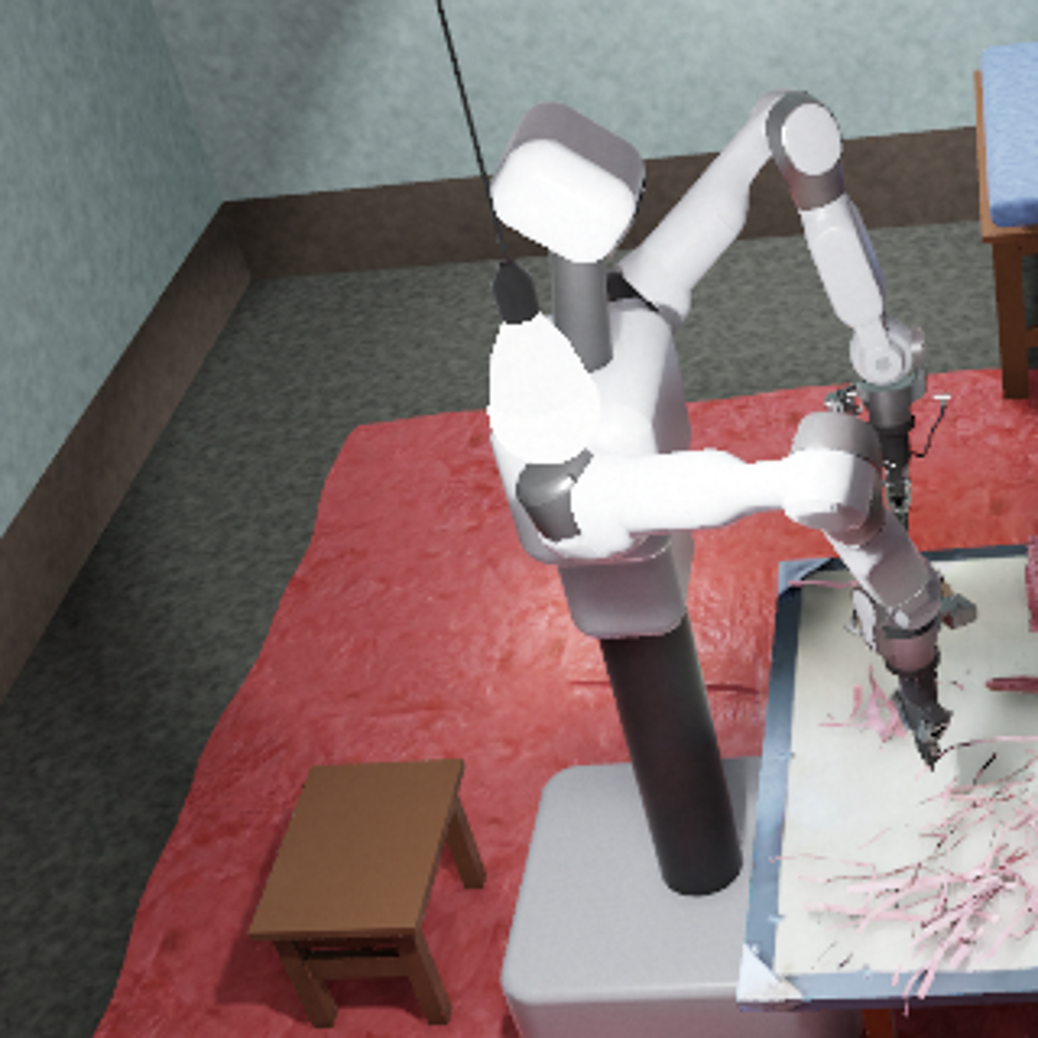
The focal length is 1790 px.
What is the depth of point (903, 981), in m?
2.200
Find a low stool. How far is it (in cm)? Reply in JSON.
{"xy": [381, 893], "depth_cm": 278.4}
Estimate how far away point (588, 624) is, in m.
2.330
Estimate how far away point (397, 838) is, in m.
2.874
